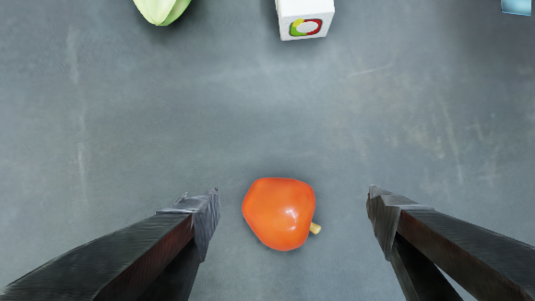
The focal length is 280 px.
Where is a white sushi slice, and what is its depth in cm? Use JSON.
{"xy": [314, 18], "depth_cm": 19.3}
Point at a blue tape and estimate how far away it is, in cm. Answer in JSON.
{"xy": [518, 2], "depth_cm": 23.0}
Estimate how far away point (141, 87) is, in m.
0.220
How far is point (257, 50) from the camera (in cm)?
22.4
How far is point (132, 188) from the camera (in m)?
0.214
